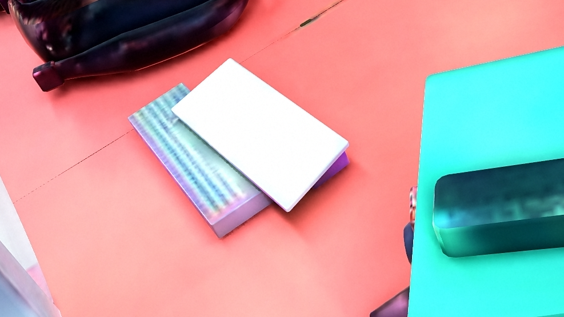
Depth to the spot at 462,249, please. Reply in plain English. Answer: The spot at 462,249 is at a depth of 16.9cm.
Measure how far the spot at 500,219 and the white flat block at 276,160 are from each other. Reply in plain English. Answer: Measured in 3D, the distance from the spot at 500,219 to the white flat block at 276,160 is 16.0cm.
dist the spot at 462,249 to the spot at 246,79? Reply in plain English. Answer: A string stretched from the spot at 462,249 to the spot at 246,79 would measure 20.4cm.
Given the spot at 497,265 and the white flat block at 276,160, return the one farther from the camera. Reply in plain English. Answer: Of the spot at 497,265 and the white flat block at 276,160, the more remote from the camera is the white flat block at 276,160.
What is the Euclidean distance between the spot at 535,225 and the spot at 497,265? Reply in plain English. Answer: The real-world distance between the spot at 535,225 and the spot at 497,265 is approximately 1.1cm.
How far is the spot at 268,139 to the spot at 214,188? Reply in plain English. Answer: The Euclidean distance from the spot at 268,139 to the spot at 214,188 measures 2.7cm.
